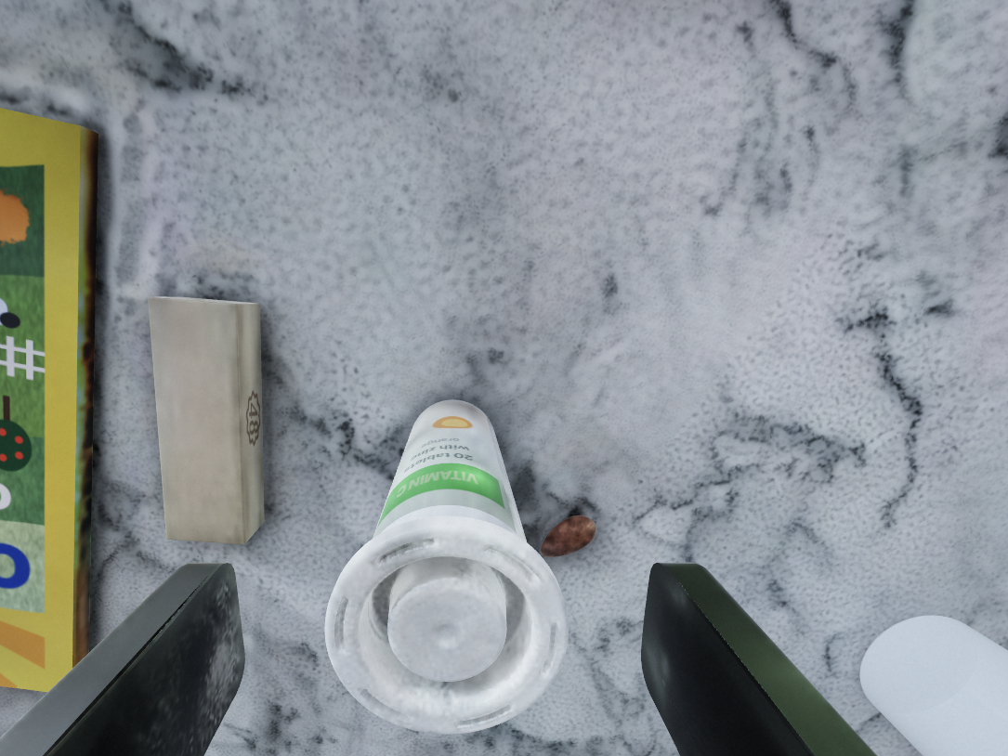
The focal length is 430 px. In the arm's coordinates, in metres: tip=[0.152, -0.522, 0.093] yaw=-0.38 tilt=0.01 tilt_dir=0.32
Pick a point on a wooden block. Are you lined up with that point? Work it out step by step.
Wooden block: pixel (228, 348)
Where the gripper would land: (452, 444)
Error right in the image ≈ -0.063 m
Error up in the image ≈ 0.033 m
Image right, in the arm's axes = (cos(yaw), sin(yaw)) = (cos(-0.38), sin(-0.38)) = (0.929, -0.371)
Image up, in the arm's axes = (-sin(yaw), cos(yaw)) = (0.371, 0.929)
Move = error right × image right + error up × image up = -0.063 × (0.929, -0.371) + 0.033 × (0.371, 0.929) = (-0.046, 0.054) m
New position = tip + move = (0.152, -0.522) + (-0.046, 0.054) = (0.106, -0.468) m
Distance to move = √((-0.046)² + 0.054²) = 0.071 m
Lined up (within 0.02 m)? 0.071 ≥ 0.02, so no
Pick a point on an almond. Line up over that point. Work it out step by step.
Almond: pixel (572, 535)
Where the gripper would land: (452, 444)
Error right in the image ≈ 0.040 m
Error up in the image ≈ -0.030 m
Image right, in the arm's axes = (cos(yaw), sin(yaw)) = (cos(-0.38), sin(-0.38)) = (0.929, -0.371)
Image up, in the arm's axes = (-sin(yaw), cos(yaw)) = (0.371, 0.929)
Move = error right × image right + error up × image up = 0.040 × (0.929, -0.371) + (-0.030) × (0.371, 0.929) = (0.026, -0.043) m
New position = tip + move = (0.152, -0.522) + (0.026, -0.043) = (0.178, -0.565) m
Distance to move = √(0.026² + (-0.043)²) = 0.050 m
Already lined up (within 0.02 m)? 0.050 ≥ 0.02, so no
